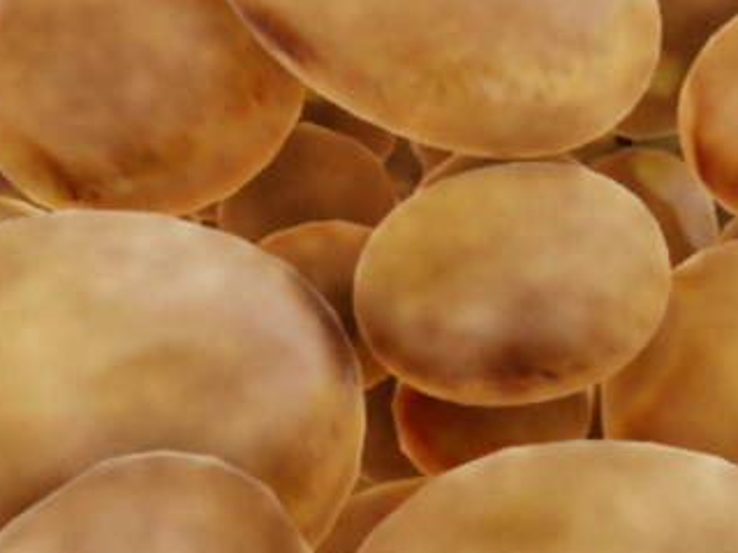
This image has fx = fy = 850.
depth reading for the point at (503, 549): 3.1 inches
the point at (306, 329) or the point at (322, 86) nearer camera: The point at (306, 329)
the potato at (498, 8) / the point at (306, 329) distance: 2.1 inches
